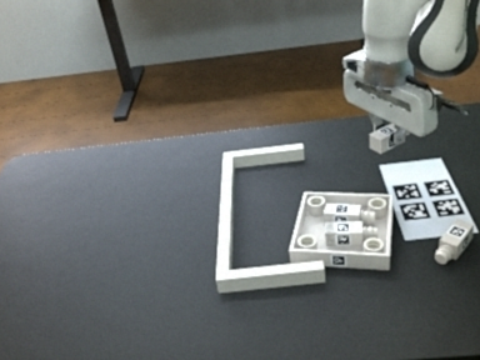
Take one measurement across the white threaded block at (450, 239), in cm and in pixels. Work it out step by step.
Real span ≈ 4.0 cm
Edges: (443, 234), (463, 249)
Span in pixels = √((463 − 443)² + (249 − 234)²) = 25 px
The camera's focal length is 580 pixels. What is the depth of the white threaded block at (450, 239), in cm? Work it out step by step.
Distance from the camera = focal length × real span ÷ span in pixels = 580 × 4.0 ÷ 25 = 92.8 cm
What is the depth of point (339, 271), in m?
0.958
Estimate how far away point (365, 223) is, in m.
1.030
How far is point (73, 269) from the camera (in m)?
1.044
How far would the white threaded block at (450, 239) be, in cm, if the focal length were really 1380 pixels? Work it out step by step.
Distance from the camera = focal length × real span ÷ span in pixels = 1380 × 4.0 ÷ 25 = 220.8 cm
